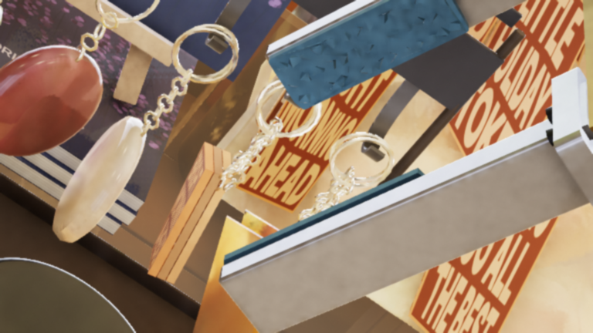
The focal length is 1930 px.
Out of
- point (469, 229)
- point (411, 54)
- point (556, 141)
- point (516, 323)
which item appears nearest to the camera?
point (556, 141)

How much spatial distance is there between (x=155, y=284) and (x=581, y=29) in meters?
0.184

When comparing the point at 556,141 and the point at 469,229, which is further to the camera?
the point at 469,229

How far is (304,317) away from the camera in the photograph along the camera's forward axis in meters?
0.445

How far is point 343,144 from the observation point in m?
0.625

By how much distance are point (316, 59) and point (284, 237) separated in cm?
8.9

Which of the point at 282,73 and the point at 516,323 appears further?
the point at 516,323

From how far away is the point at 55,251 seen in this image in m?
0.709

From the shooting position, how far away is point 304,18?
1.268 m

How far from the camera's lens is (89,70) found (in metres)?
0.634

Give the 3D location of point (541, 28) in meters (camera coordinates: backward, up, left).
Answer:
(-0.701, 0.050, -0.089)

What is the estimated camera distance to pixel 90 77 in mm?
636

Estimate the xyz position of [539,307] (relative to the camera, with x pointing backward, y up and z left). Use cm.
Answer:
(-80.5, -5.9, -10.1)

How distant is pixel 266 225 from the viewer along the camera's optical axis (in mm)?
665

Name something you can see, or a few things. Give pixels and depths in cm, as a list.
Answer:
- reddish-brown key charm [69,99]: 63.8 cm
- white key charm [105,160]: 63.6 cm
- wooden block key charm [205,177]: 64.2 cm

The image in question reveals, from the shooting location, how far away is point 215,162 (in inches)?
25.51

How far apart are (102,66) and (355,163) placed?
10.9 centimetres

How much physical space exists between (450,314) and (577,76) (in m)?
0.387
